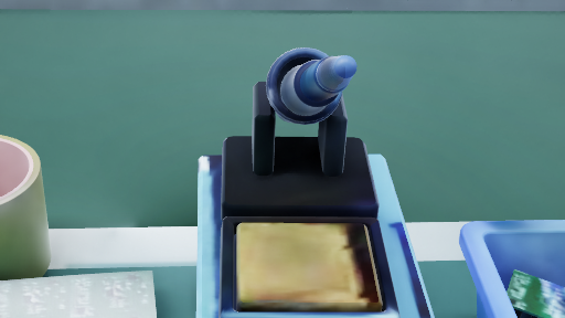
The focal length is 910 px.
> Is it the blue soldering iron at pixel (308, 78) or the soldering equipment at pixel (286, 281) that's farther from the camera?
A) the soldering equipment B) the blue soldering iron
A
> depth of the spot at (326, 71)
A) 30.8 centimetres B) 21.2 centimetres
A
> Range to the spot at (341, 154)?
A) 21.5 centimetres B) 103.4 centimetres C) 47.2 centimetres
C
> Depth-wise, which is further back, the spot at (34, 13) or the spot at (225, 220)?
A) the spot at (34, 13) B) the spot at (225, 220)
A
